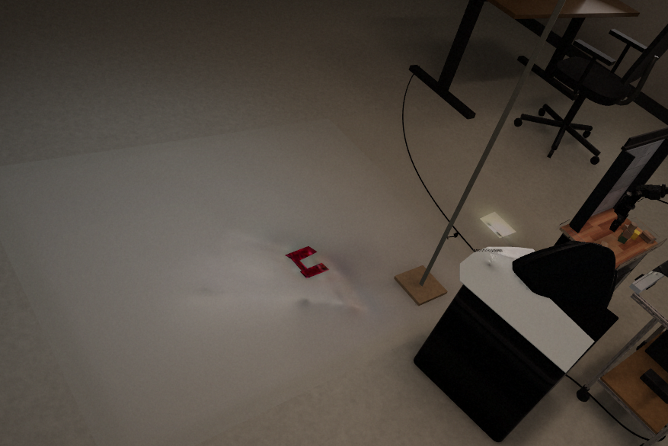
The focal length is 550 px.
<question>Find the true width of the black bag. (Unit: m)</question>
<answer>0.22 m</answer>
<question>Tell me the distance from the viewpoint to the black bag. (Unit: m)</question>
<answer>1.87 m</answer>
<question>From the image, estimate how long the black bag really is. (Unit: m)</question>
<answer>0.36 m</answer>
